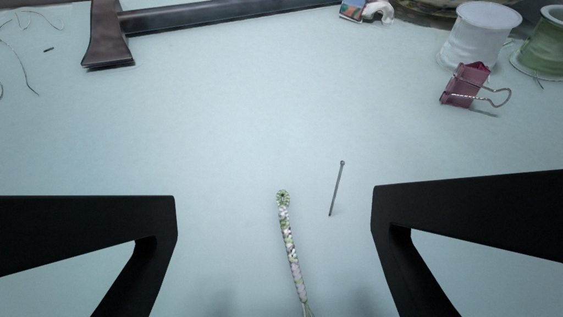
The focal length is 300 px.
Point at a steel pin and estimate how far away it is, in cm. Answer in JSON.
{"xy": [340, 174], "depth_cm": 14.4}
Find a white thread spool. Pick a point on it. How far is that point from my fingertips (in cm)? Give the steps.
Where the fingertips would meet: at (273, 212), depth: about 9.0 cm
White thread spool: at (476, 39), depth: about 24.2 cm
Ahead = object depth - fingertip depth = 24.2 - 9.0 = 15.2 cm
Right of the fingertips: about 16.1 cm
Down from the fingertips: about -11.3 cm
Straight-line distance = sqrt(ahead^2 + right^2 + down^2) = sqrt(15.2^2 + 16.1^2 + (-11.3)^2) = 24.9 cm
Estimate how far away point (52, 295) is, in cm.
13.8
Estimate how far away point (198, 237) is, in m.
0.158
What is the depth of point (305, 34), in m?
0.311
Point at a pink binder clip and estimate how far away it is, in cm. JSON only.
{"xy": [463, 83], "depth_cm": 22.2}
